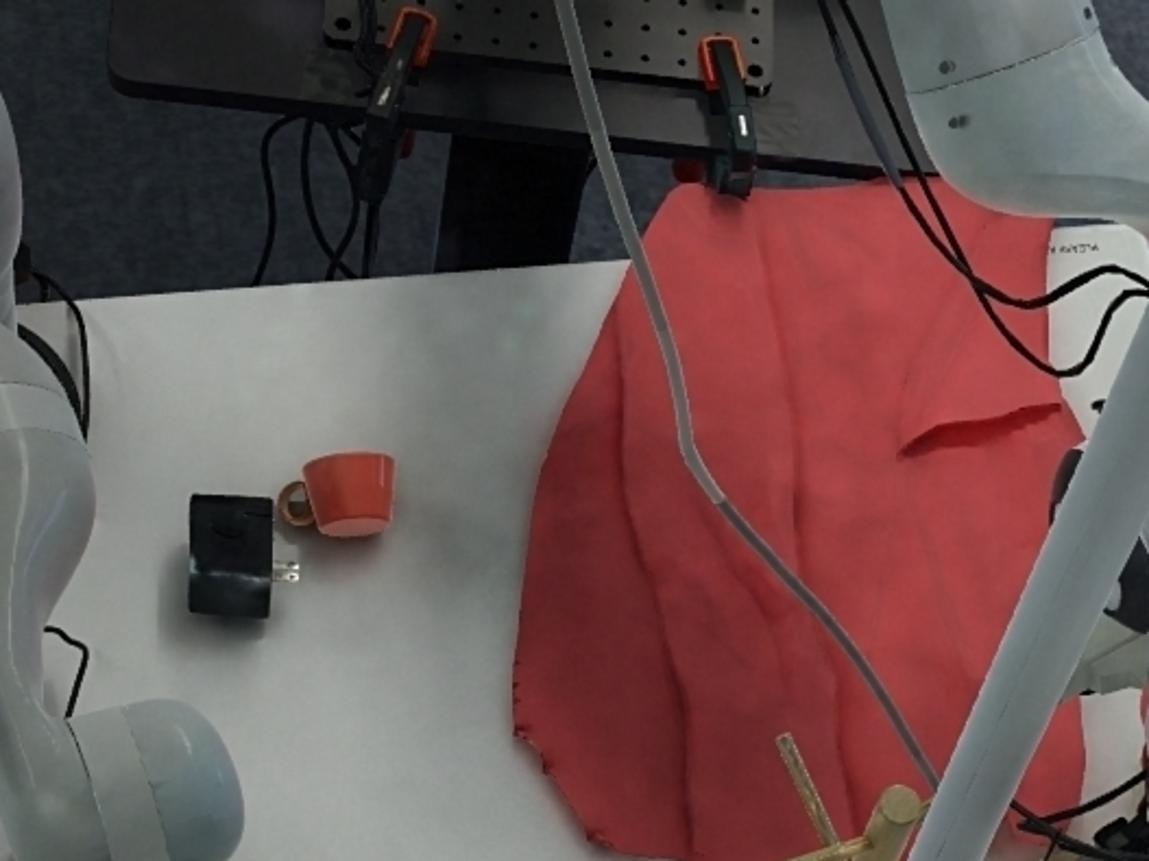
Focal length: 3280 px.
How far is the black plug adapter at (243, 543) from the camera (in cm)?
201.2
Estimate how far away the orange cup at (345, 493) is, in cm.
213.9
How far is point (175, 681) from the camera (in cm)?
200.6
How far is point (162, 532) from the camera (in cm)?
204.5
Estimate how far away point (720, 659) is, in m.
2.078
